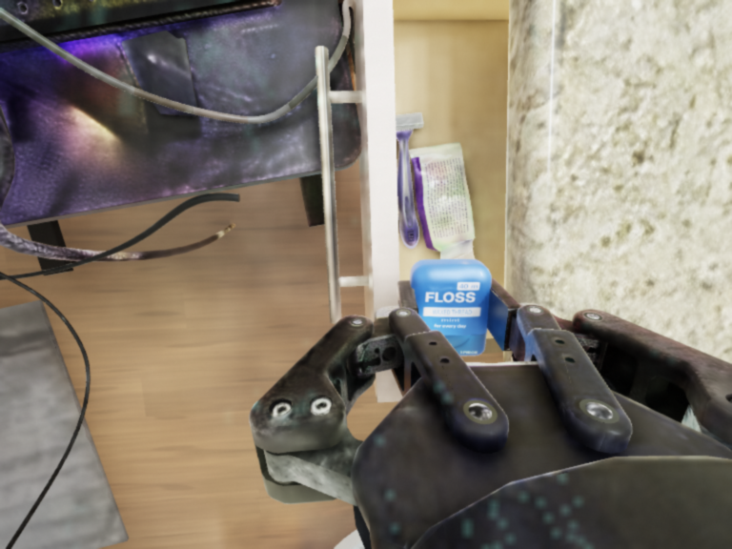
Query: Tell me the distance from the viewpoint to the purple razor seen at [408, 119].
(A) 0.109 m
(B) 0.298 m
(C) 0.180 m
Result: B
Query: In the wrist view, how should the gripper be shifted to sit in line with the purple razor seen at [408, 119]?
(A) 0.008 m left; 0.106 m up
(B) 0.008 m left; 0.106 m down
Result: A
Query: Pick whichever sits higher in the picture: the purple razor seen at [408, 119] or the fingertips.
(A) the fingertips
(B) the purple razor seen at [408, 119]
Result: B
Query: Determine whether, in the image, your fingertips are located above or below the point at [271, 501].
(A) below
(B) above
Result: B
